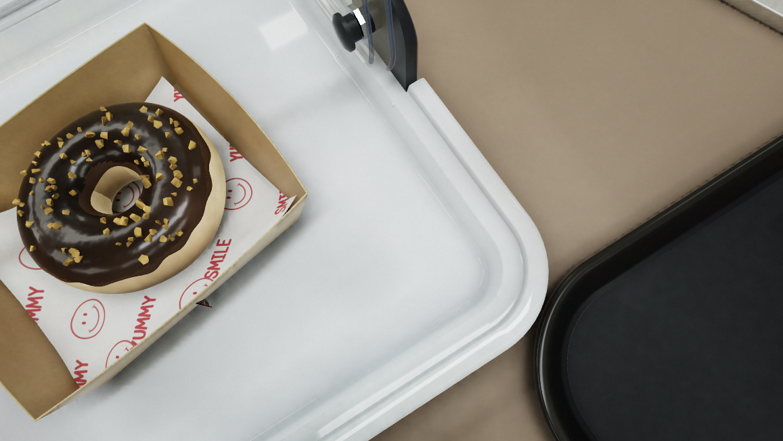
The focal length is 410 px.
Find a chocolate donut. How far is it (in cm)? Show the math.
Location: (77, 204)
Edge pixels: (80, 117), (162, 282)
Size in the image = √((162 − 80)² + (282 − 117)²) = 184 px
Actual size ≈ 8.8 cm
Distance from the camera = focal length × actual size / size in the image = 410 × 8.8 / 184 = 19.6 cm
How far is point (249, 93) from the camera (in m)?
0.229
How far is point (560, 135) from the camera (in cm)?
21.6
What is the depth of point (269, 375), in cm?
19.3
